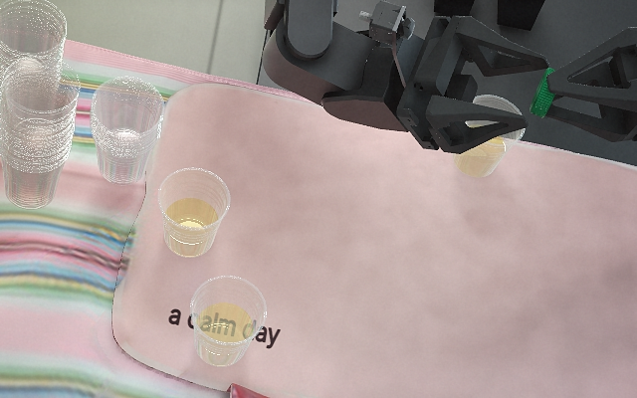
proximity winner the clear plastic cups at x=124, y=106 vs pixel x=251, y=17	clear plastic cups at x=124, y=106
camera depth of the green bottle cap at x=539, y=98 (centimetres)	84.9
range the filled cup at x=198, y=209 to pixel x=580, y=362 (centimetres)	40.0
sensor-to-filled cup at x=198, y=209 distance (centimetres)	101.9
measured depth of pixel x=580, y=362 (centimetres)	103.3
distance camera to pixel x=273, y=103 (centimetres)	114.5
camera range to pixel x=67, y=206 (centimetres)	103.3
